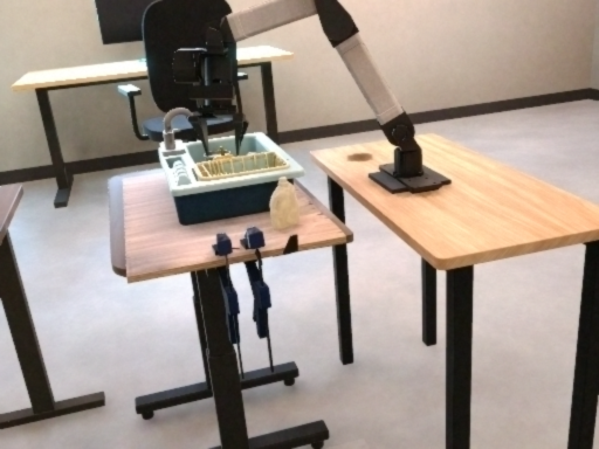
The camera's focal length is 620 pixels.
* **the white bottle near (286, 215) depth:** 3.8 ft
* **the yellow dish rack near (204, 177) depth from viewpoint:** 4.0 ft
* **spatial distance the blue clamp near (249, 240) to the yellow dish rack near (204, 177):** 0.8 ft
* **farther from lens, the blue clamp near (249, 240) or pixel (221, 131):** pixel (221, 131)
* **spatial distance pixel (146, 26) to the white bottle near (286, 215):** 6.8 ft
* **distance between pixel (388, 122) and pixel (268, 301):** 1.6 ft
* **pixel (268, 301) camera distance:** 3.5 ft
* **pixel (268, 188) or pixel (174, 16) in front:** pixel (268, 188)
